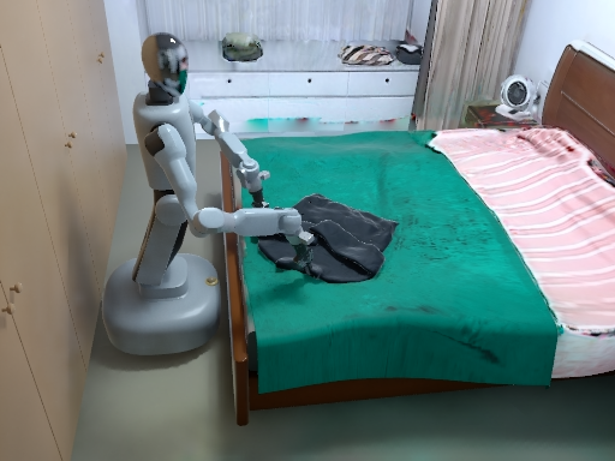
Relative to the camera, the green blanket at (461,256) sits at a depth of 2.71 meters.
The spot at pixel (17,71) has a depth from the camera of 1.91 meters.
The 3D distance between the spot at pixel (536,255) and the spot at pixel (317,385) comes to 1.19 meters.
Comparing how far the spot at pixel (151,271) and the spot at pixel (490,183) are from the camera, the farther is the spot at pixel (490,183).
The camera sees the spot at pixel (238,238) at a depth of 2.78 meters.
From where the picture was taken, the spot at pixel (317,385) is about 2.49 meters away.
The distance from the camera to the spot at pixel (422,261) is 2.65 meters.
